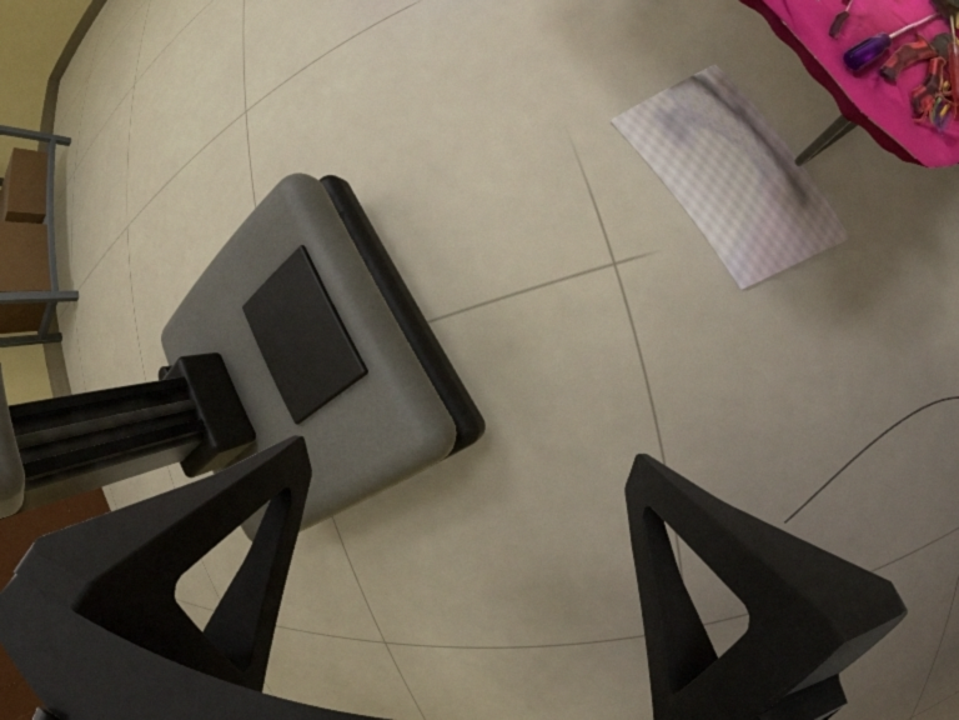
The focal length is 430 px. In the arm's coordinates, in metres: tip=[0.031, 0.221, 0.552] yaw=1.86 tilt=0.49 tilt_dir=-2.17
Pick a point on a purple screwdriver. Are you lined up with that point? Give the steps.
Purple screwdriver: at (850, 56)
Going straight down, the gripper lands at: (591, 344)
Gap right in the picture ≈ 0.252 m
Gap up in the picture ≈ 0.291 m
Picture right, in the arm's axes = (cos(yaw), sin(yaw)) = (cos(1.86), sin(1.86)) = (-0.285, 0.958)
Picture up, in the arm's axes = (-sin(yaw), cos(yaw)) = (-0.958, -0.285)
Move = gap right × picture right + gap up × picture up = 0.252 × (-0.285, 0.958) + 0.291 × (-0.958, -0.285) = (-0.351, 0.158) m
Target = tip + move = (0.031, 0.221) + (-0.351, 0.158) = (-0.320, 0.379) m
Length of the move = √((-0.351)² + 0.158²) = 0.385 m
Lined up (within 0.02 m)? 0.385 ≥ 0.02, so no
